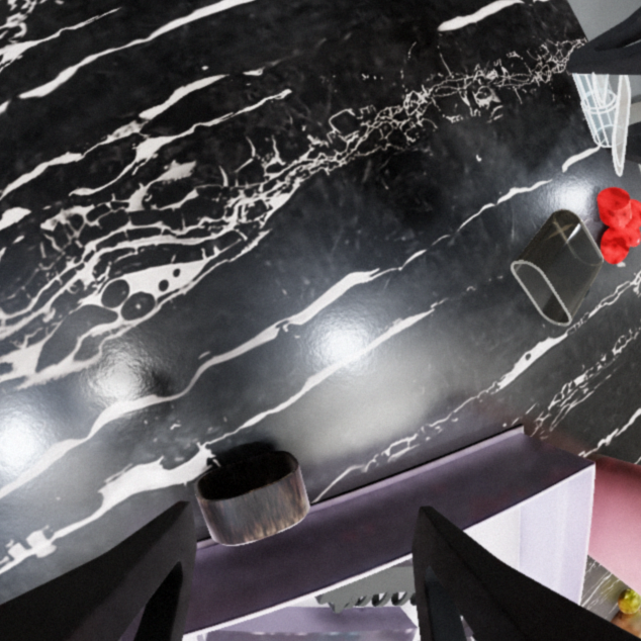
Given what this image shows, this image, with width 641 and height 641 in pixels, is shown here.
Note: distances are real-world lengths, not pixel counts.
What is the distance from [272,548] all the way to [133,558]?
0.438ft

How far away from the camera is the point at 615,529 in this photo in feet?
0.74

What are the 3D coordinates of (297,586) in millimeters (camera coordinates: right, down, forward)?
(-8, 98, 161)

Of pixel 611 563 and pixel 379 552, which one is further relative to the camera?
pixel 611 563

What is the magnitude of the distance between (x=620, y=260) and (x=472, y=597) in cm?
26.2

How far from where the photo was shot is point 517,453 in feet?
0.76

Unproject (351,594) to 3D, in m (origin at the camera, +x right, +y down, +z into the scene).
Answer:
(0.016, 0.133, 0.211)

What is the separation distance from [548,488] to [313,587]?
113 millimetres

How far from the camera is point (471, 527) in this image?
0.18 metres

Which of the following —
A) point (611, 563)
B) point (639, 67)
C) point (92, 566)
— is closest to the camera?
point (92, 566)

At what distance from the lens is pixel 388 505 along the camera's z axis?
0.21 metres

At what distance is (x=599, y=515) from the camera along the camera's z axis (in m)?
0.24

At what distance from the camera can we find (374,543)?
18.1 centimetres

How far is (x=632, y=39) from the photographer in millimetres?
161

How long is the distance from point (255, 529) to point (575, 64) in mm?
238

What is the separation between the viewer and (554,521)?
0.760 ft

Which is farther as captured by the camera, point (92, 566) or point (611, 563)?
point (611, 563)
